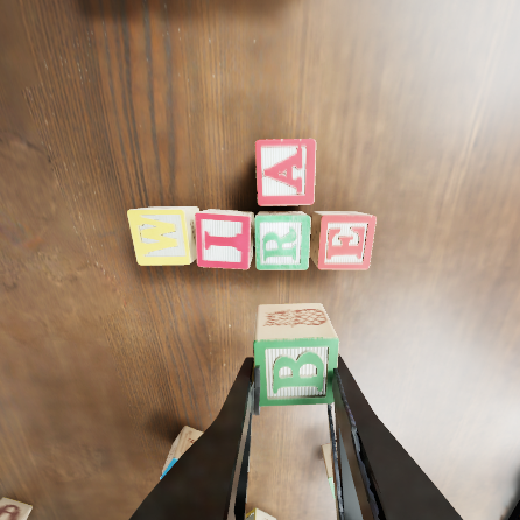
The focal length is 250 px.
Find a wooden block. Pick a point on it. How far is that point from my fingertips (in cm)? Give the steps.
Where the fingertips would meet: pixel (291, 370), depth: about 10.7 cm
Wooden block: pixel (219, 244), depth: about 13.7 cm
Ahead = object depth - fingertip depth = 13.7 - 10.7 = 3.0 cm
Right of the fingertips: about -3.7 cm
Down from the fingertips: about -5.8 cm
Straight-line distance = sqrt(ahead^2 + right^2 + down^2) = sqrt(3.0^2 + (-3.7)^2 + (-5.8)^2) = 7.5 cm
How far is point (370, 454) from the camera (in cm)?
5.9
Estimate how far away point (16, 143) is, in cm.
14.4
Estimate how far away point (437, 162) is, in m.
0.151
